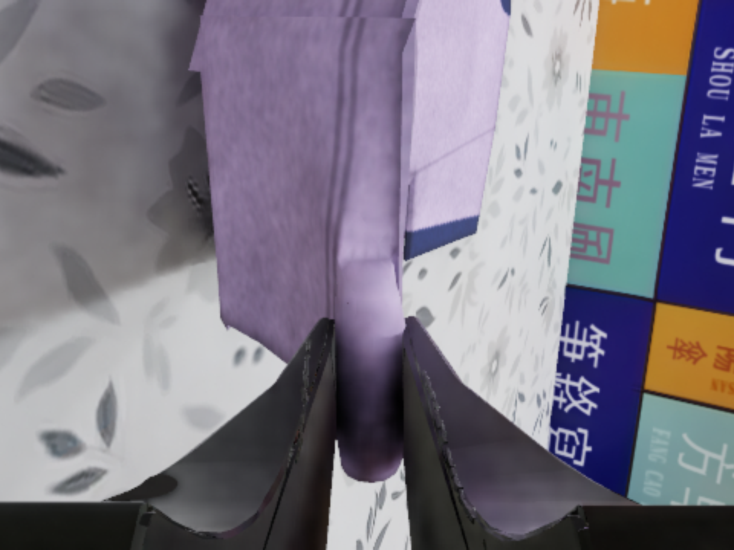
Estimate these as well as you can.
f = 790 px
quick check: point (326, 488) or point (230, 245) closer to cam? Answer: point (326, 488)
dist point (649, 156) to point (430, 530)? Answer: 752 mm or so.
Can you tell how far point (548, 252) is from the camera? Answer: About 765 mm from the camera.
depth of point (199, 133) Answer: Somewhere near 287 mm.
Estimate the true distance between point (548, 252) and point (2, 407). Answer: Approximately 606 mm.
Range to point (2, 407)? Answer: Roughly 232 mm.
